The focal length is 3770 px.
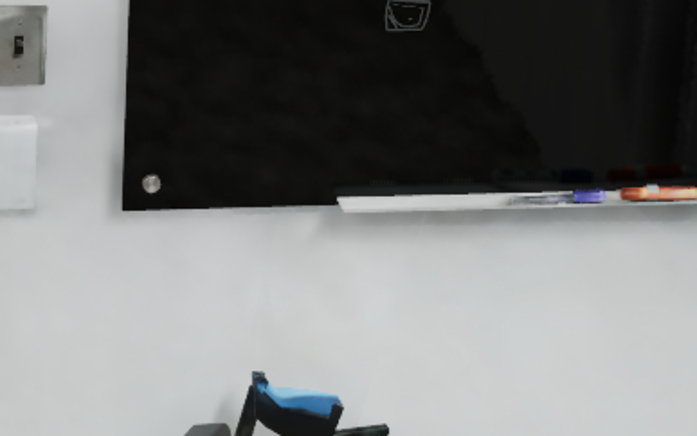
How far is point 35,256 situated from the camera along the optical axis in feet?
16.511

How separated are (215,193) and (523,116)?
1.403 feet

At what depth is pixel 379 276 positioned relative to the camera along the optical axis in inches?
202.81

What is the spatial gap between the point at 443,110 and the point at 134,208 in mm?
434

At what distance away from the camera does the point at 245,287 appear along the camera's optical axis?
5.117 meters

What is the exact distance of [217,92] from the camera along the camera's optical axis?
4965mm

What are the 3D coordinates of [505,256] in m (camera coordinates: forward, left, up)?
(5.179, -0.215, -0.053)

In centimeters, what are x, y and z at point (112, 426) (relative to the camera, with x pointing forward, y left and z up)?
(515.9, 32.3, -28.5)

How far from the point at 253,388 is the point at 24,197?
0.418m

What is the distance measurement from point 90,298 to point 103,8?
41.6cm

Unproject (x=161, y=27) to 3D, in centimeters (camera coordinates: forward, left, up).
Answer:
(491.2, 24.4, 24.8)

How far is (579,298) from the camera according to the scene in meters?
5.230

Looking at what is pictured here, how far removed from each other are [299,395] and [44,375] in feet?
1.141

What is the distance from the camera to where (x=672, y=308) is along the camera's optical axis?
5268 mm

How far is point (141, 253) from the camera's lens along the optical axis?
5.064 meters

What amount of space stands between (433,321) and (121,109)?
21.73 inches

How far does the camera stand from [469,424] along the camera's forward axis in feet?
17.302

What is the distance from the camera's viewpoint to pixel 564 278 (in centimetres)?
521.2
